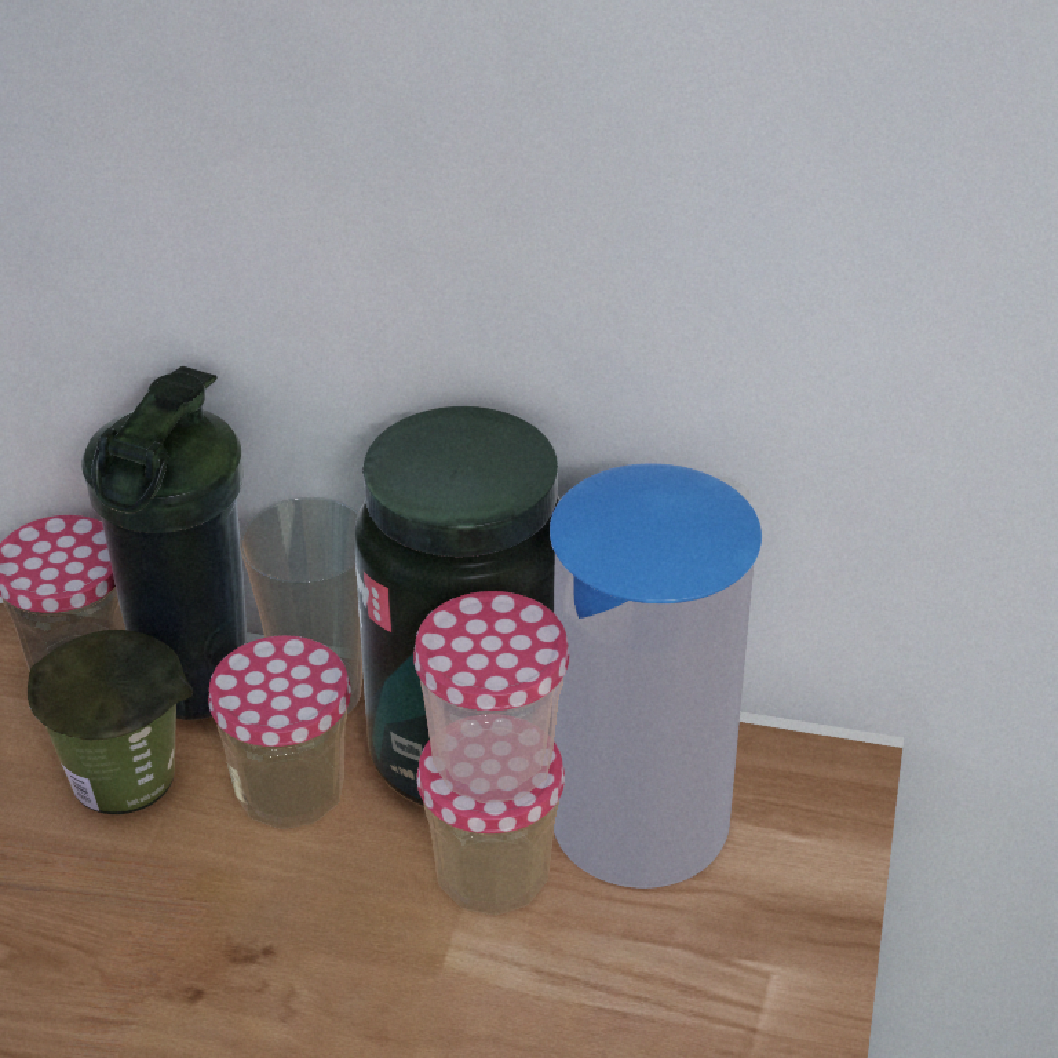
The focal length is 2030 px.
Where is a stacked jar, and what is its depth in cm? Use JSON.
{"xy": [524, 734], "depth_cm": 110.9}
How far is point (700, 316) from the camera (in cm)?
114.2
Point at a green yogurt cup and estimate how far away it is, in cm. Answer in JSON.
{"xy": [105, 677], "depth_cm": 124.2}
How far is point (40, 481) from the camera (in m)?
1.342
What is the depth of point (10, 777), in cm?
129.3
